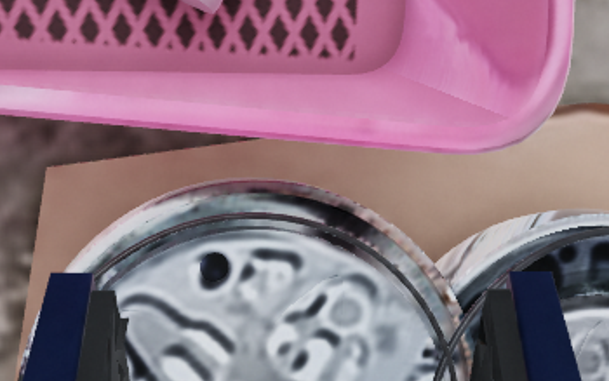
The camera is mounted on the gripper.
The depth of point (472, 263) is 14.9 inches.
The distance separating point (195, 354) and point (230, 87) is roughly 3.2 inches.
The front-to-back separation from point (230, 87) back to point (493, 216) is 2.4 inches.
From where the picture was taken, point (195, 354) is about 13.6 inches away.
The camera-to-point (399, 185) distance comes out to 16.8 inches.
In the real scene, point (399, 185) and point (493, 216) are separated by 1.4 inches, point to point.
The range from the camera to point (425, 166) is 16.8 inches.
